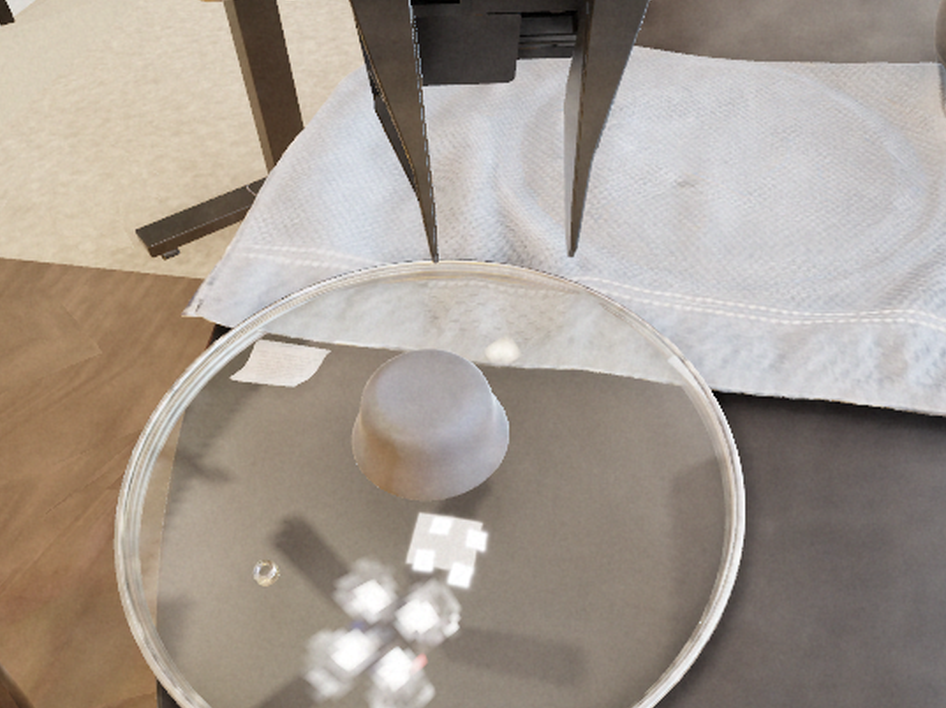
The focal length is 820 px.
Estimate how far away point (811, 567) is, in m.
0.33
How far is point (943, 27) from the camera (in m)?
0.56
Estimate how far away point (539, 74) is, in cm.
60.1
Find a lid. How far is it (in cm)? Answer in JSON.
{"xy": [455, 612], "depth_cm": 29.7}
